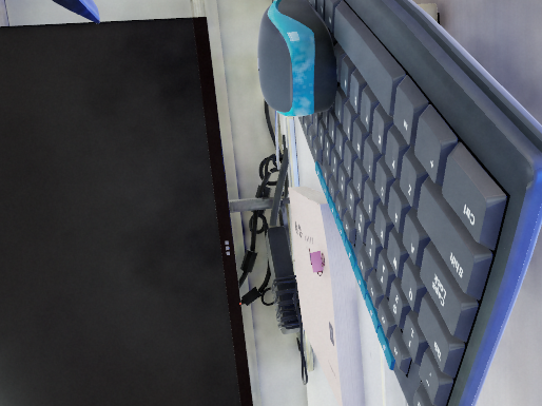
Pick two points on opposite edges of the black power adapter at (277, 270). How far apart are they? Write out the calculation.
Physical span ≈ 13.6 cm
Opposite edges: (275, 226), (280, 329)
Span in pixels = sqrt((280 - 275)^2 + (329 - 226)^2) = 103 px
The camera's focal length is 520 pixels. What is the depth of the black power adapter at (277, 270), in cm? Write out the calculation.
Depth = focal length * physical span / span in pixels = 520 * 13.6 / 103 = 68.7 cm
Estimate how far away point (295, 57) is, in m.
0.265
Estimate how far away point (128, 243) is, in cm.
63.0
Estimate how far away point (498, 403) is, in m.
0.306
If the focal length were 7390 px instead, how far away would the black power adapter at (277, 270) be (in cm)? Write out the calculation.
Depth = focal length * physical span / span in pixels = 7390 * 13.6 / 103 = 975.8 cm
